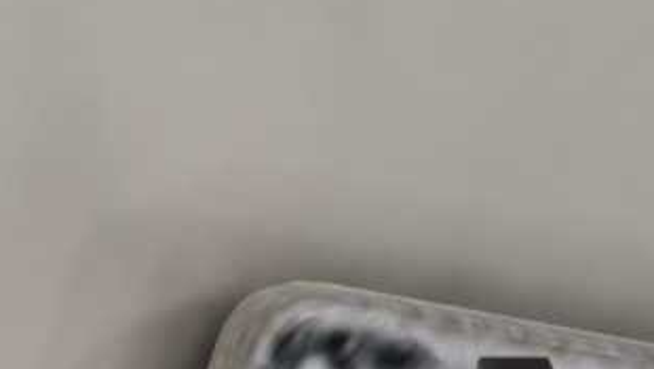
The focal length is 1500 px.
Question: How far away from the viewer does the spot at (275, 351) sit?
Answer: Its depth is about 20.3 centimeters.

Question: How far away from the viewer does the spot at (212, 365) sit?
Answer: Its depth is about 21.8 centimeters.

Question: How far away from the viewer does the spot at (237, 351) sit?
Answer: Its depth is about 20.9 centimeters.

Question: How far away from the viewer does the spot at (321, 308) sit?
Answer: Its depth is about 20.5 centimeters.

